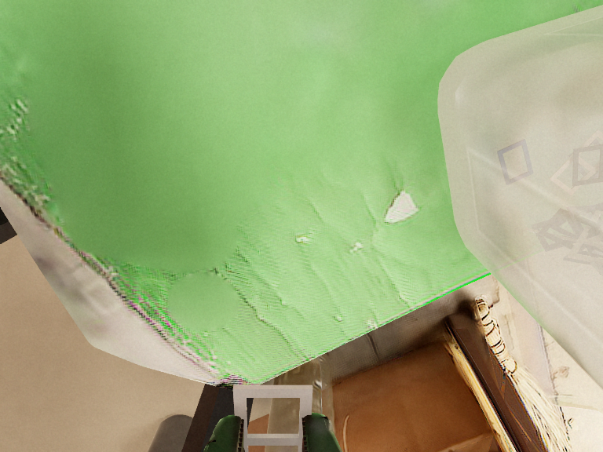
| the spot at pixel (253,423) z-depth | 872 millimeters. |
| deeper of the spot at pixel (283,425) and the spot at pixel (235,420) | The spot at pixel (283,425). |
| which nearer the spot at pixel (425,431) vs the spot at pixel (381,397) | The spot at pixel (425,431). |
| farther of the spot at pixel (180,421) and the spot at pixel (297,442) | The spot at pixel (180,421). |
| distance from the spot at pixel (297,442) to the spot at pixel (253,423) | 853 millimeters. |
